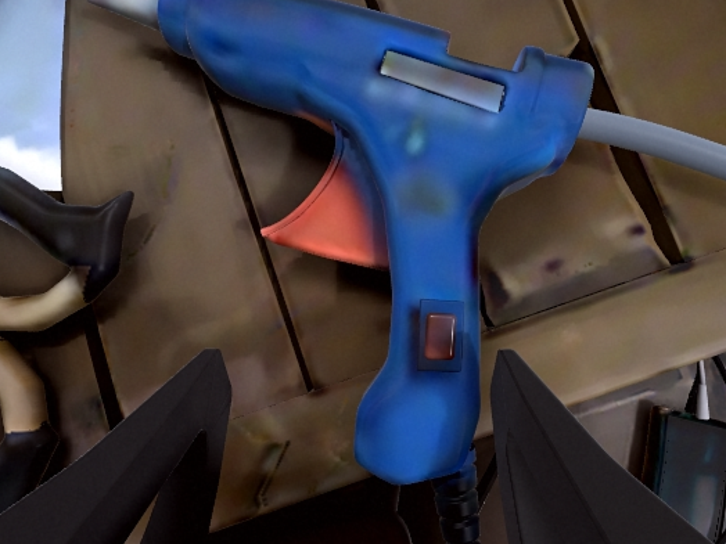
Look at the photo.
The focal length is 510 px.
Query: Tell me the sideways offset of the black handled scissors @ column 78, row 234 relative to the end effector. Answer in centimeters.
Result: 7.1 to the left
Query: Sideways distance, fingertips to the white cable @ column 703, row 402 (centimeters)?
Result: 28.0 to the right
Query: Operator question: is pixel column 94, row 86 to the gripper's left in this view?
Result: yes
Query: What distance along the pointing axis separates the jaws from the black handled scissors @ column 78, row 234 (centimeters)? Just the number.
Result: 3.6
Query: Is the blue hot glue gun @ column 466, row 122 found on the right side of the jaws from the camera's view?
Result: yes
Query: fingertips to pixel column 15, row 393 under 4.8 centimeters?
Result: no
